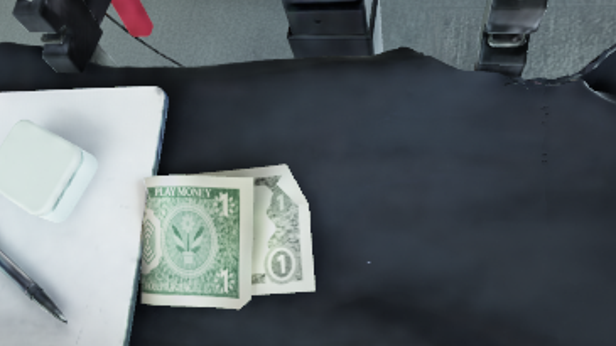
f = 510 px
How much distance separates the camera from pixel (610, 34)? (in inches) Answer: 40.7 in
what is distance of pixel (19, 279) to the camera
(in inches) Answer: 9.9 in
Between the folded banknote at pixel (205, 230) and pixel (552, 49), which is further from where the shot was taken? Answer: pixel (552, 49)
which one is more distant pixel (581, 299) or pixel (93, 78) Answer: pixel (93, 78)
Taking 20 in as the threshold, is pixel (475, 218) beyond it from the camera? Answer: no
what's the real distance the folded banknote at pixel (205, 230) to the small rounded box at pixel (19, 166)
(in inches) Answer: 4.4 in
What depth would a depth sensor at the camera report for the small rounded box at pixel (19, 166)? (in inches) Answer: 10.3 in
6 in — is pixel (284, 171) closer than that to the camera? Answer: no
